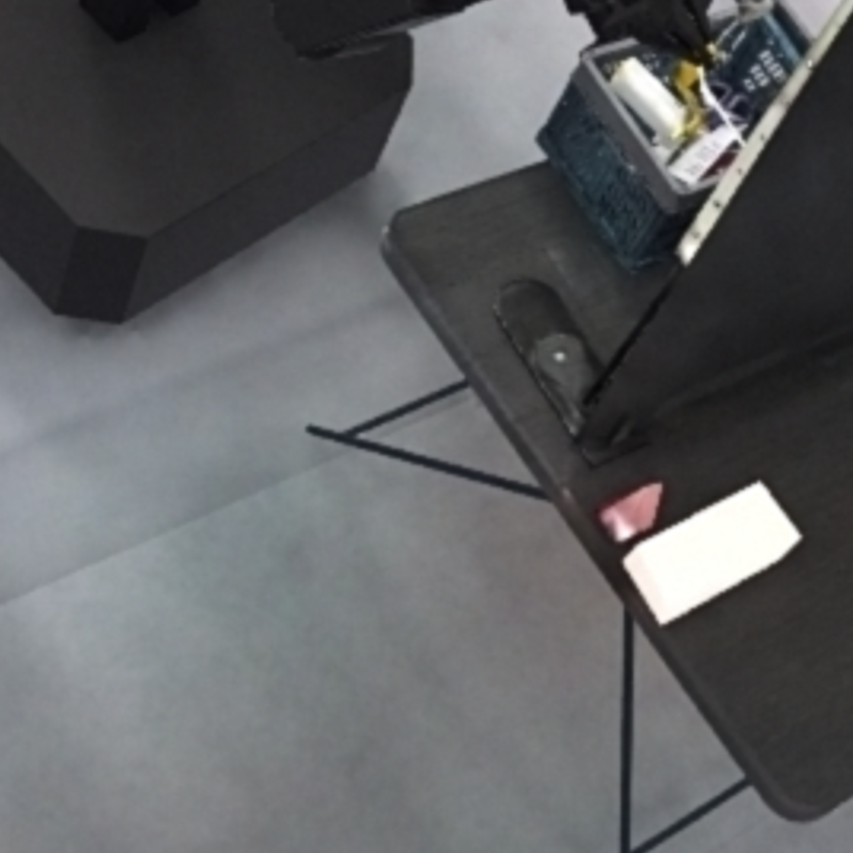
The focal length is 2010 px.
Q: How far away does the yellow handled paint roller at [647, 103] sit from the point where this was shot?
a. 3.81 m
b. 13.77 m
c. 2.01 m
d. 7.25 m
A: c.
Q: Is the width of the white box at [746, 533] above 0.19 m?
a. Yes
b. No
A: b.
